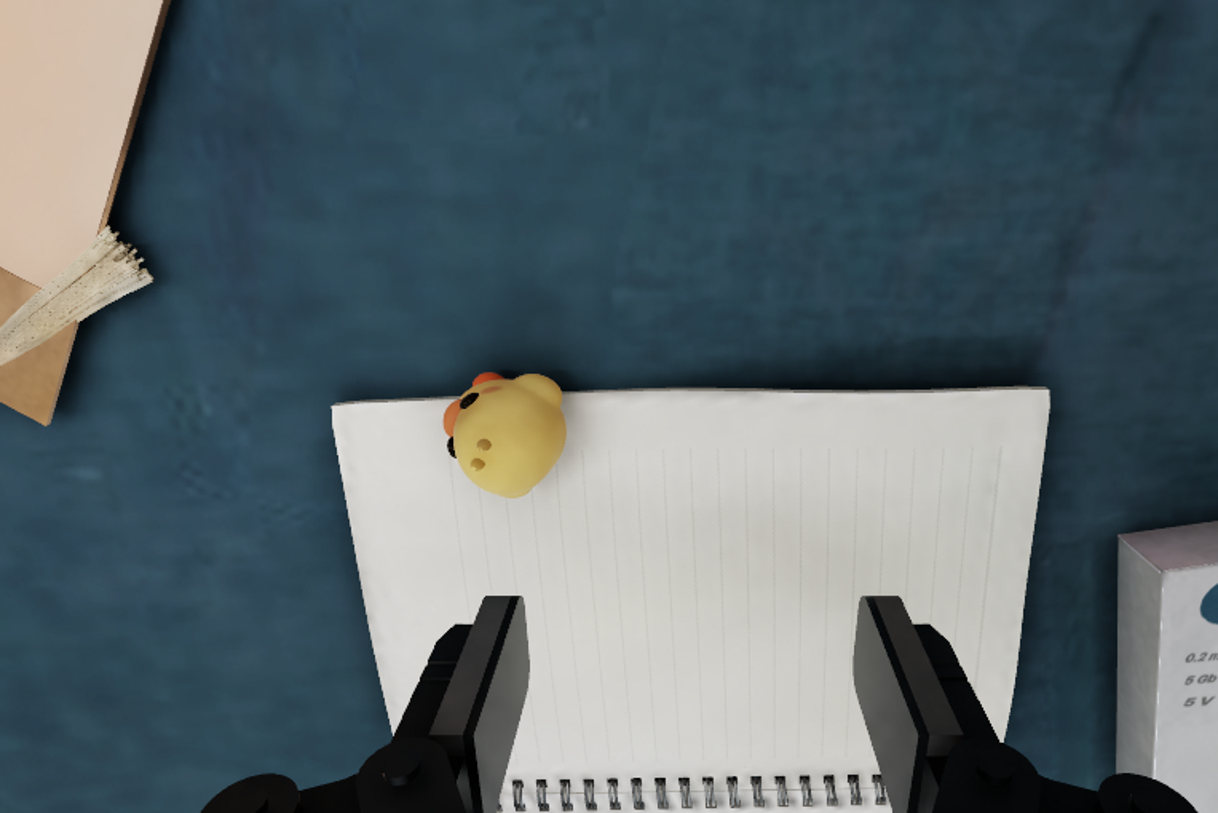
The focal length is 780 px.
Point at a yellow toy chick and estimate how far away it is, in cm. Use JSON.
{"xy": [508, 456], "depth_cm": 20.0}
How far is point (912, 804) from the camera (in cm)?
11.9
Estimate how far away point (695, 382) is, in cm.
22.8
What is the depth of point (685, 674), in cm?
25.1
